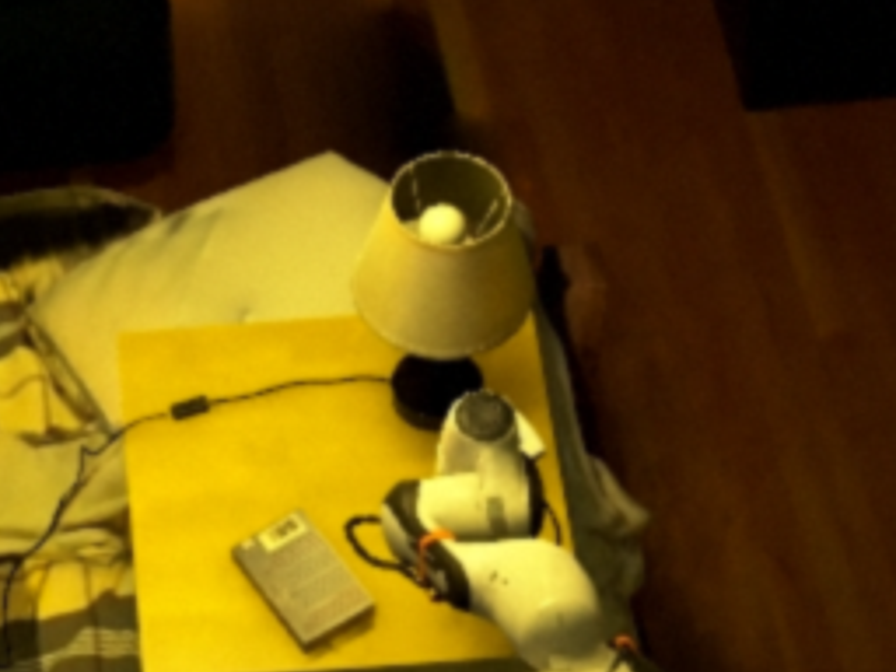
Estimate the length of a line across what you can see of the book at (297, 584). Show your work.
Actual size ≈ 11.2 cm
Edge pixels: (269, 606), (339, 554)
Size in pixels = √((339 - 269)² + (606 - 554)²) = 87 px
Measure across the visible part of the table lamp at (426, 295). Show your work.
Actual size ≈ 21.5 cm
Edge pixels: (360, 315), (529, 266)
Size in pixels = √((529 - 360)² + (315 - 266)²) = 176 px
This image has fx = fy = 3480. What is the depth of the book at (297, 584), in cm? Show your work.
Distance from the camera = focal length × actual size / size in pixels = 3480 × 11.2 / 87 = 448.0 cm
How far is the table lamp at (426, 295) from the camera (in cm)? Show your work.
Distance from the camera = focal length × actual size / size in pixels = 3480 × 21.5 / 176 = 425.1 cm
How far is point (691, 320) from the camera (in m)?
5.922
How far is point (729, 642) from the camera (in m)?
5.520
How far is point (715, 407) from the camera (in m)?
5.806
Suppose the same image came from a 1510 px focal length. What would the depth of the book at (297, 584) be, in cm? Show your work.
Distance from the camera = focal length × actual size / size in pixels = 1510 × 11.2 / 87 = 194.4 cm
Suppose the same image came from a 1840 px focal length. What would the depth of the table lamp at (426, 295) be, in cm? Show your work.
Distance from the camera = focal length × actual size / size in pixels = 1840 × 21.5 / 176 = 224.8 cm
